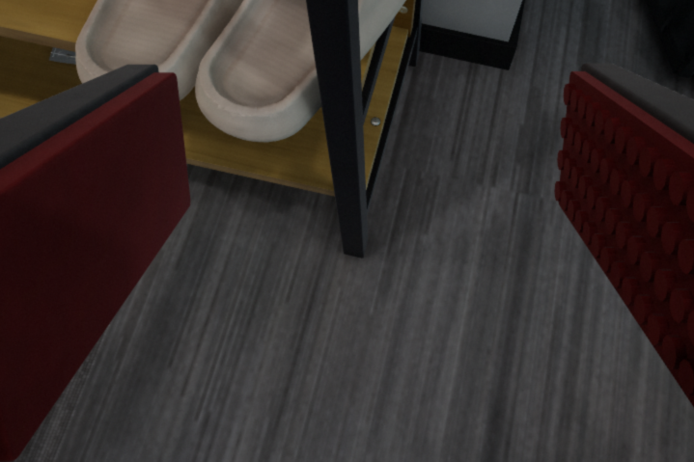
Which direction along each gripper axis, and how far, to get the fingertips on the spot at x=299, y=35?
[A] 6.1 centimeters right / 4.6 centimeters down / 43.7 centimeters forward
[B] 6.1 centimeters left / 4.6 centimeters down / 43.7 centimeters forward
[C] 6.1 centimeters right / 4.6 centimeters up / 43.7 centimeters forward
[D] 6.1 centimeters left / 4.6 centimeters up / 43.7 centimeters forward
B
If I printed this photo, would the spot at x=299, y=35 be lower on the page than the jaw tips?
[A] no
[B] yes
A
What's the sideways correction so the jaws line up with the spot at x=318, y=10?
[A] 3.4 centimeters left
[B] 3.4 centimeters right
A
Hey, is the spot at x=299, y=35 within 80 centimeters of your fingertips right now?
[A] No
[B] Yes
B
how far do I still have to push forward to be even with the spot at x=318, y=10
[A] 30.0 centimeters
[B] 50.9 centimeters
A
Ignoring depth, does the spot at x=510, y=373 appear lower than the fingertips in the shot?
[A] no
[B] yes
B
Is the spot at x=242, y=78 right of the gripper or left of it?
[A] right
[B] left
B
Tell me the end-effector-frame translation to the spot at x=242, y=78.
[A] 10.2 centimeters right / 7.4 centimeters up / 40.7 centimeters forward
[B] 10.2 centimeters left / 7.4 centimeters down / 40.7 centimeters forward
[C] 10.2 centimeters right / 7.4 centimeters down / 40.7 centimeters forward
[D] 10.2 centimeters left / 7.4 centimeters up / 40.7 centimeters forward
B
